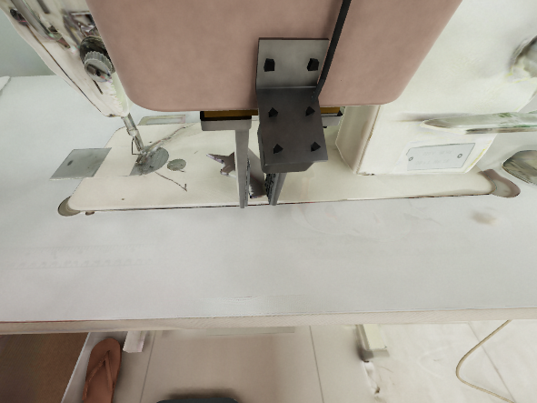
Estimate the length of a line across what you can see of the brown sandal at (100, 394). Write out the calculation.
Physical size ≈ 10.3 cm
Edge pixels: (82, 391), (113, 397)
Size in pixels = √((113 − 82)² + (397 − 391)²) = 32 px
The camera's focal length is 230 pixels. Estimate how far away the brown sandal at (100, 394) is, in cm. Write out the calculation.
Distance from the camera = focal length × physical size / size in pixels = 230 × 10.3 / 32 = 74.0 cm
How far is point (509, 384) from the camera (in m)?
0.735
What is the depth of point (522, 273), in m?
0.187
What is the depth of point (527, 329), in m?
0.831
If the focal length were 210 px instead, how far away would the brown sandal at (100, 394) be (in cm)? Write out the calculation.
Distance from the camera = focal length × physical size / size in pixels = 210 × 10.3 / 32 = 67.6 cm
